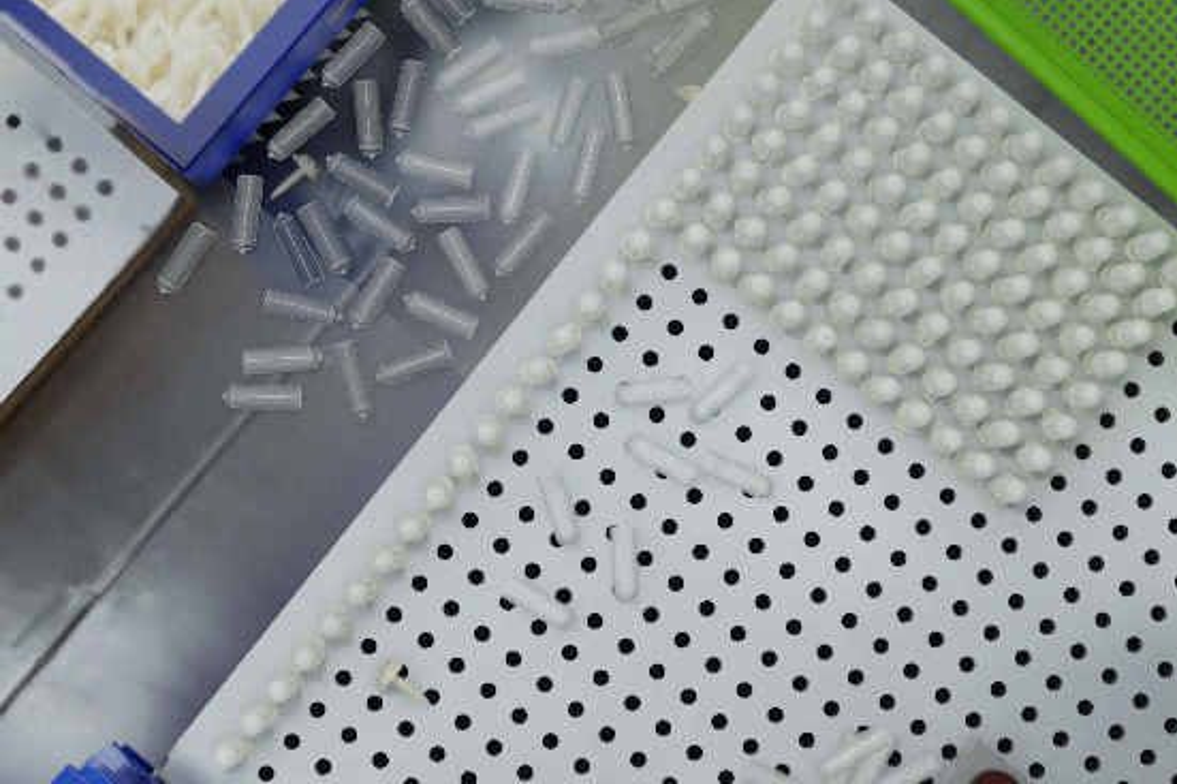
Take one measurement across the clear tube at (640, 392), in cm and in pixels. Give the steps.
Real size ≈ 4.8 cm
Edges: (611, 397), (689, 386)
Size in pixels = √((689 - 611)² + (397 - 386)²) = 79 px
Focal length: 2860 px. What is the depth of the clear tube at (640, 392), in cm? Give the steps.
Distance = focal length · real size / size in pixels = 2860 · 4.8 / 79 = 173.8 cm
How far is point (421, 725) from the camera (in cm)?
173.5
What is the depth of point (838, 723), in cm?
174.6
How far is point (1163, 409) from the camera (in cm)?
181.6
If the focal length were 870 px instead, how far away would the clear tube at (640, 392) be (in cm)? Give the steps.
Distance = focal length · real size / size in pixels = 870 · 4.8 / 79 = 52.9 cm
